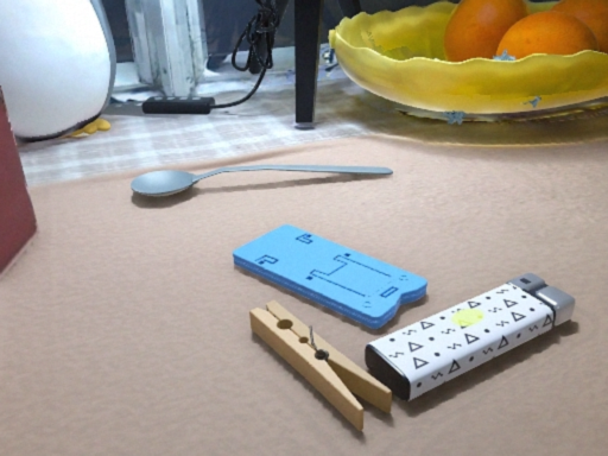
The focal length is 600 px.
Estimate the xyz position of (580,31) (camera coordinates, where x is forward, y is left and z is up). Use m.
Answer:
(0.423, -0.194, 0.138)

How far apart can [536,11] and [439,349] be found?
471mm

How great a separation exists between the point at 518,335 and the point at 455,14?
1.200 feet

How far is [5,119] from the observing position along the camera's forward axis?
27.3cm

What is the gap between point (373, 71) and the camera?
0.41 m

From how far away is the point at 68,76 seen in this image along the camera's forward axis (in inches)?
16.01

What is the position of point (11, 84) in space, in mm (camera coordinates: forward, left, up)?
(388, 189, 92)

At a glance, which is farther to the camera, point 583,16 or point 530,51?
point 583,16

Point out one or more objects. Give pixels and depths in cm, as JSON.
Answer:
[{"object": "white patterned lighter", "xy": [489, 331], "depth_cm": 20.7}, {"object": "black rectangular bar", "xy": [147, 107], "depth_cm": 47.5}, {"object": "wooden clothes peg", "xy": [329, 372], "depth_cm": 19.4}, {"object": "metal spoon", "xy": [159, 178], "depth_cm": 35.4}, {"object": "yellow fruit bowl", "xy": [365, 44], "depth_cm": 49.2}, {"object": "blue rectangular block", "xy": [343, 291], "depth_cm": 24.0}]

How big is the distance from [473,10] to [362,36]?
91 millimetres

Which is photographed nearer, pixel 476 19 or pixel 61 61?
pixel 61 61

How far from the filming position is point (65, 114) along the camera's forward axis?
0.42 metres

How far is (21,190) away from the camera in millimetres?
287

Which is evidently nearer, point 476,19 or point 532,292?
point 532,292

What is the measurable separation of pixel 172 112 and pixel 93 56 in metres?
0.07

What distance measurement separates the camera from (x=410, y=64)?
38.9 cm

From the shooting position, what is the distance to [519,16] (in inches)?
18.76

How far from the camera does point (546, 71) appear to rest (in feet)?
1.25
